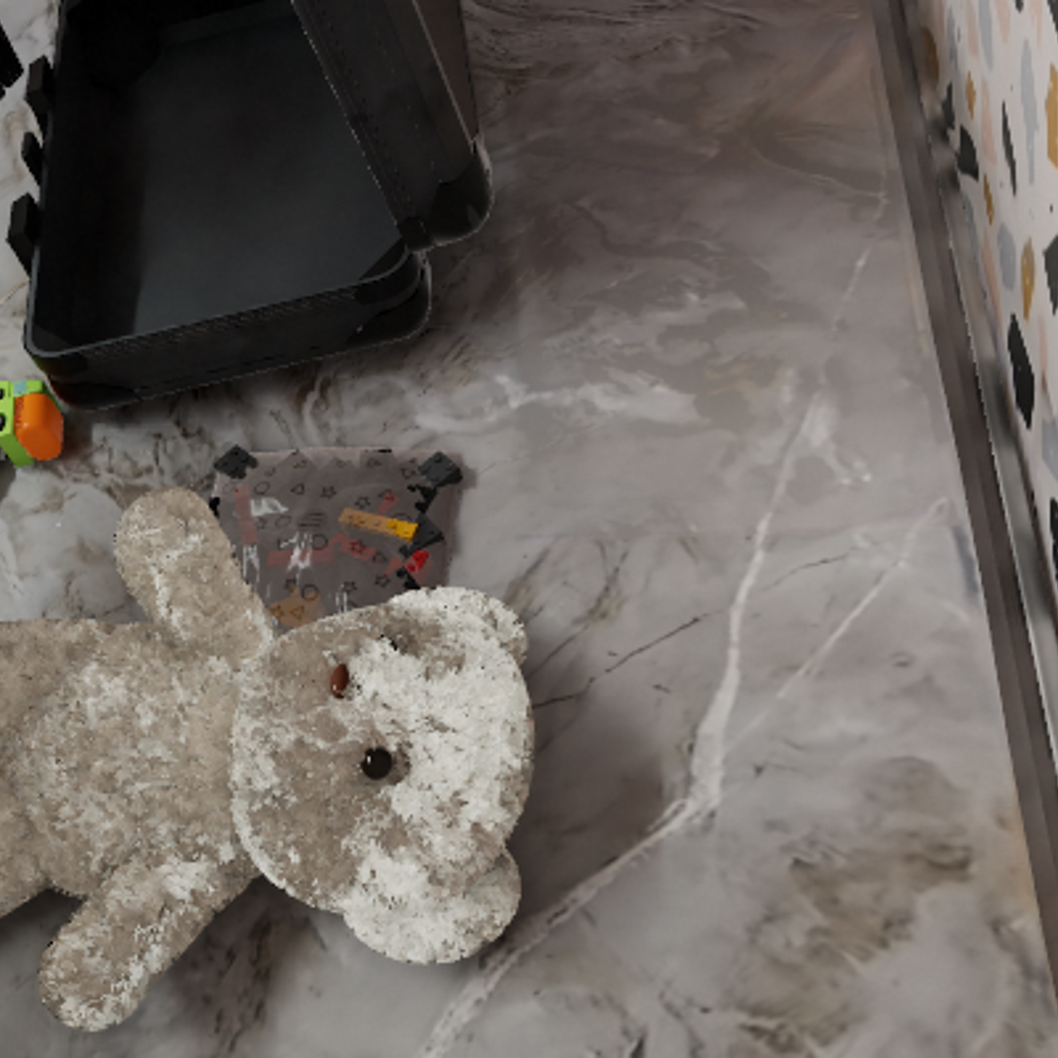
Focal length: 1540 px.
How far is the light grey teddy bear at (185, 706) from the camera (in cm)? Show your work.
Actual span ≈ 20.0 cm
Edge pixels: (133, 1009), (217, 521)
Span in the image = sqrt((217 - 133)^2 + (1009 - 521)^2) = 495 px
Depth = focal length * actual span / span in the image = 1540 * 20.0 / 495 = 62.2 cm
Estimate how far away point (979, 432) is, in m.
0.745
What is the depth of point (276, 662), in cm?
58.6
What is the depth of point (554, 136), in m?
0.895
